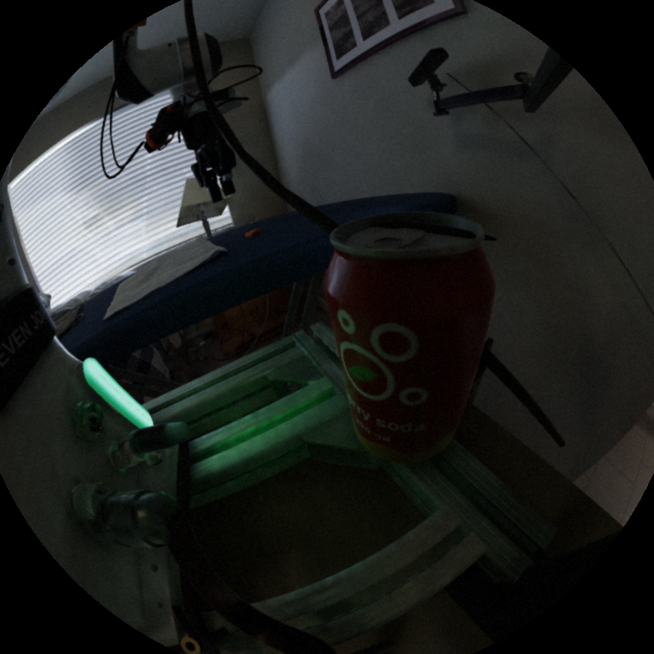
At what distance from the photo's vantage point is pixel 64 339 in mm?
270

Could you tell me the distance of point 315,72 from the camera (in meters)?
0.70

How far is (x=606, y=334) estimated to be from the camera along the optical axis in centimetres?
28.3

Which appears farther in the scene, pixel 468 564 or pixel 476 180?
pixel 476 180

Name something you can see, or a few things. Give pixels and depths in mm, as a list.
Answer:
- red soda can (383, 306): 64 mm
- white cloth (173, 264): 395 mm

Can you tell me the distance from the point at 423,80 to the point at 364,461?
29.23 inches

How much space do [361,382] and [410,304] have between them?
0.04 meters

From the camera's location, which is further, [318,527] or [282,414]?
[282,414]

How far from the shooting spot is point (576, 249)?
1.008ft

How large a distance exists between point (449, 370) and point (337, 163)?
45.87 inches

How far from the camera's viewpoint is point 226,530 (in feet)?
0.41

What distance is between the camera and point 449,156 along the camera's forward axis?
1.618 ft

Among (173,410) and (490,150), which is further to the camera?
(490,150)

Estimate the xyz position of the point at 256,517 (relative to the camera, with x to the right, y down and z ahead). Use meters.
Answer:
(-0.050, 0.136, 0.135)

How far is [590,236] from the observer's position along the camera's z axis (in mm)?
262

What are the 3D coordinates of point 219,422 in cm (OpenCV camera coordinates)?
(-10.2, 9.1, 20.6)

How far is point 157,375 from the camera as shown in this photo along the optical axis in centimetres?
83.2

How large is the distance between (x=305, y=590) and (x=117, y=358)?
14.23 inches
